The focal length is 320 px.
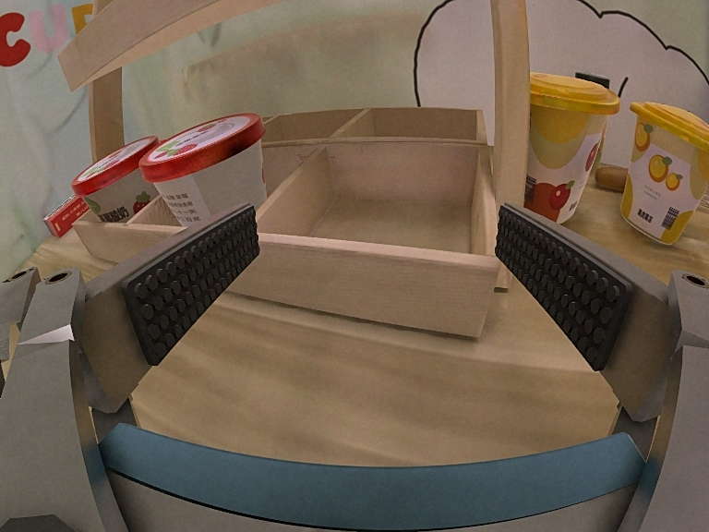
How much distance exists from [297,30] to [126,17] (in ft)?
0.81

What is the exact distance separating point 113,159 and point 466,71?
389 millimetres

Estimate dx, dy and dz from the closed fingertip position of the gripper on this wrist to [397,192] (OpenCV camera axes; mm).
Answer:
(26, -41, 127)

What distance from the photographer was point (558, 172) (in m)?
0.18

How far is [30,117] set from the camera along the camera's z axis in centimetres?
28.5

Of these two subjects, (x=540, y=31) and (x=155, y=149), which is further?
(x=540, y=31)

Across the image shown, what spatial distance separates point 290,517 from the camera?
0.02m

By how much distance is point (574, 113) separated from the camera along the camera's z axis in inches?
5.91

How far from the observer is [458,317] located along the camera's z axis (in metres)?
0.15

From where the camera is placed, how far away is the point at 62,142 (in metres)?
0.36

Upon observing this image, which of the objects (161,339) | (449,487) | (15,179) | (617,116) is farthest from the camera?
(15,179)

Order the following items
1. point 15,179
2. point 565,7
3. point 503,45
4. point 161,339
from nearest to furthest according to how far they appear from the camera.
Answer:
point 161,339 → point 503,45 → point 565,7 → point 15,179

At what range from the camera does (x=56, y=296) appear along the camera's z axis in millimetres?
33

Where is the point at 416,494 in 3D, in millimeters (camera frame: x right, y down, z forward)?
(4, 15, 17)

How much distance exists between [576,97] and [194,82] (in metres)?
0.54

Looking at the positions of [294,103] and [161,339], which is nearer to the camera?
[161,339]

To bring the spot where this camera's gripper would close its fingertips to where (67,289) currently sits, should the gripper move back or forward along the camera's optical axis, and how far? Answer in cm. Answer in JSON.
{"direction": "back", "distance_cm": 9.8}

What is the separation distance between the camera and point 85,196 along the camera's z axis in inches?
8.31

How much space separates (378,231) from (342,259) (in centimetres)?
9.1

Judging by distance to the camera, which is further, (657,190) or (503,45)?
(657,190)

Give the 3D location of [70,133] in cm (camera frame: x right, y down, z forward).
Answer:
(-50.2, -23.5, 37.4)

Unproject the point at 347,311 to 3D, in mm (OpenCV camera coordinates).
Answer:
(-4, 25, 177)

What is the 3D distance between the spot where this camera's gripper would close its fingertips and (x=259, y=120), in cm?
13.5

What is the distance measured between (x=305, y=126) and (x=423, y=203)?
8.94 inches

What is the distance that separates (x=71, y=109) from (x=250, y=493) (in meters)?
0.67

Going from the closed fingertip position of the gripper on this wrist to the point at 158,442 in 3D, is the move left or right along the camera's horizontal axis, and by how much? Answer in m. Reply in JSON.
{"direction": "left", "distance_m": 0.025}

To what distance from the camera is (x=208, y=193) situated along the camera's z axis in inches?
7.73
